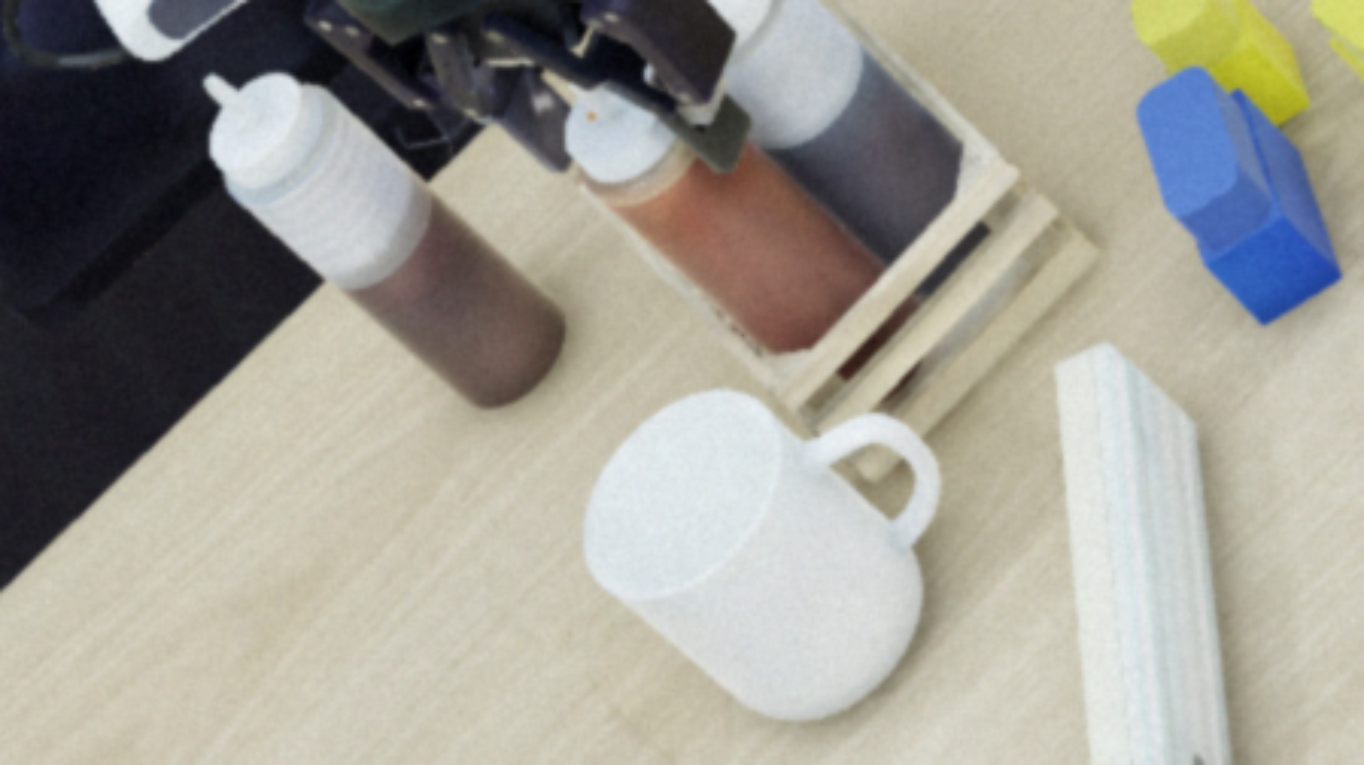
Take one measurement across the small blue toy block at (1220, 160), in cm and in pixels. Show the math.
Real span ≈ 8.4 cm
Edges: (1169, 78), (1308, 300)
Span in the image = √((1308 - 1169)² + (300 - 78)²) = 262 px
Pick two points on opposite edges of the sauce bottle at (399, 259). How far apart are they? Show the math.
Real span ≈ 4.8 cm
Edges: (357, 306), (449, 205)
Span in the image = √((449 - 357)² + (306 - 205)²) = 137 px
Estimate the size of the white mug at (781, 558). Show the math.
Real span ≈ 11.2 cm
Edges: (583, 526), (920, 581)
Span in the image = √((920 - 583)² + (581 - 526)²) = 341 px
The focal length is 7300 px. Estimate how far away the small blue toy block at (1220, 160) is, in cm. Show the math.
Depth = focal length · real span / span in the image = 7300 · 8.4 / 262 = 234.0 cm
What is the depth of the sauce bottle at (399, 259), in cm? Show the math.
Depth = focal length · real span / span in the image = 7300 · 4.8 / 137 = 255.8 cm
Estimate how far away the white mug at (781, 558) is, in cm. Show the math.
Depth = focal length · real span / span in the image = 7300 · 11.2 / 341 = 239.8 cm
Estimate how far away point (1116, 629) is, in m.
2.26
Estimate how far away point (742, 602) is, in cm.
233.8
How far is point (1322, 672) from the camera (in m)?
2.27
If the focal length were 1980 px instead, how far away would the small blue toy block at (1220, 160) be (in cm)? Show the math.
Depth = focal length · real span / span in the image = 1980 · 8.4 / 262 = 63.5 cm
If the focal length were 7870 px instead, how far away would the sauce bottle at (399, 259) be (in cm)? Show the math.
Depth = focal length · real span / span in the image = 7870 · 4.8 / 137 = 275.7 cm
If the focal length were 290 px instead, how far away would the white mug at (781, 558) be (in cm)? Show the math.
Depth = focal length · real span / span in the image = 290 · 11.2 / 341 = 9.5 cm
